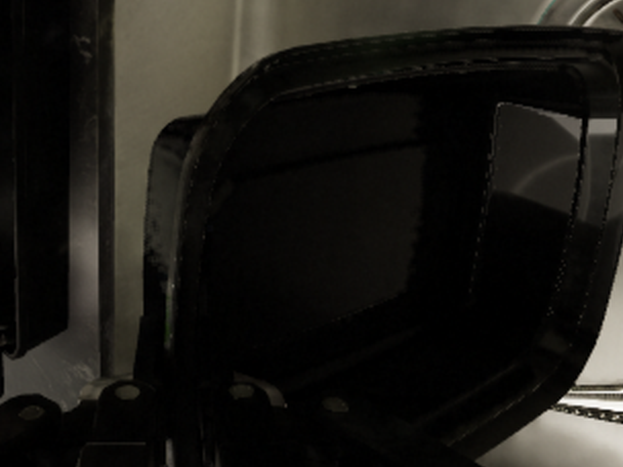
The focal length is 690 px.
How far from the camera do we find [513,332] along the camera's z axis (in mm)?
327

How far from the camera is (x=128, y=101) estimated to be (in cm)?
45.3

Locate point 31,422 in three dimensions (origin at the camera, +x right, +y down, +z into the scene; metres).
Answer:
(-0.054, 0.037, 0.125)

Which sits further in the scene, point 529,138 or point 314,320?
point 529,138

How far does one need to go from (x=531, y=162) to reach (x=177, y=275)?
0.211m

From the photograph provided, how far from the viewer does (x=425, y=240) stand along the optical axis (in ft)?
0.991

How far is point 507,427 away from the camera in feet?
0.964

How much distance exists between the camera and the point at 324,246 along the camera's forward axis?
25.7 cm

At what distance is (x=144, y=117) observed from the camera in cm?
46.7

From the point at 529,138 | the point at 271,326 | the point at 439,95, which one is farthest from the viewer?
the point at 529,138

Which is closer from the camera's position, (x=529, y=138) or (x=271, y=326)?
(x=271, y=326)

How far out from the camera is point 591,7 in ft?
1.258

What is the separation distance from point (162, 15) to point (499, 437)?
0.336m

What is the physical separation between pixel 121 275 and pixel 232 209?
289 millimetres

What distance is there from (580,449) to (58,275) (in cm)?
34.6

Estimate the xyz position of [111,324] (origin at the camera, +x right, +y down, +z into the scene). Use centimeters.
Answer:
(-14.4, 6.6, 47.9)

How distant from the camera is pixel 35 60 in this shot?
1.373ft

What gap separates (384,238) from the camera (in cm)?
28.1

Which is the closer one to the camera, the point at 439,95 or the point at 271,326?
the point at 271,326

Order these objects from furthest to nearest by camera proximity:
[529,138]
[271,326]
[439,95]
[529,138]
[439,95]
[271,326]

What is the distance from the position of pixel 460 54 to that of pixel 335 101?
0.049 meters

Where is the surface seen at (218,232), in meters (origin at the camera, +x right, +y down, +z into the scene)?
(-0.030, 0.000, 0.217)

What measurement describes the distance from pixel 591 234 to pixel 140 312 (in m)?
0.314
